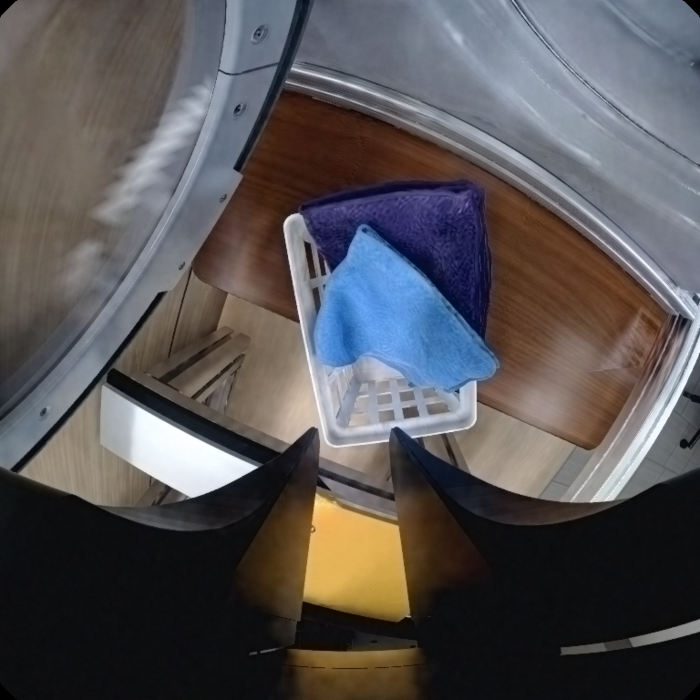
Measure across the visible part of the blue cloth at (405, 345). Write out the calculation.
Actual size ≈ 9.6 cm
Edge pixels: (328, 279), (457, 390)
Apparent size = √((457 − 328)² + (390 − 279)²) = 170 px
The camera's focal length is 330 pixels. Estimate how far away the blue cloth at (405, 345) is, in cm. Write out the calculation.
Distance = focal length × actual size ÷ apparent size = 330 × 9.6 ÷ 170 = 18.6 cm
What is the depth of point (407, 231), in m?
0.15
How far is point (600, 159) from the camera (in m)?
0.13
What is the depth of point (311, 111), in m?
0.21
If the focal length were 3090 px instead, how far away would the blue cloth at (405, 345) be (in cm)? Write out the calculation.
Distance = focal length × actual size ÷ apparent size = 3090 × 9.6 ÷ 170 = 174.5 cm
